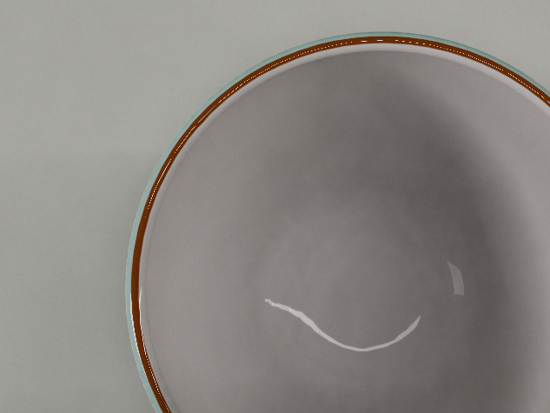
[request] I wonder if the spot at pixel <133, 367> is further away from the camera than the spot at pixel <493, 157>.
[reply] Yes
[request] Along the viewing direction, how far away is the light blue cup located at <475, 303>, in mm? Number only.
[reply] 211
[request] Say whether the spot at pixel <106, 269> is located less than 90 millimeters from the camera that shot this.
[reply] No
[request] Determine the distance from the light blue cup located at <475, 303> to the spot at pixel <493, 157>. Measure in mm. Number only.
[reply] 38
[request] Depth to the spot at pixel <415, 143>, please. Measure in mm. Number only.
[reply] 198
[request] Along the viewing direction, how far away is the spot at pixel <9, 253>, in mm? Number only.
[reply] 227
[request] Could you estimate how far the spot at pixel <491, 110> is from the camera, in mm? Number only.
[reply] 167
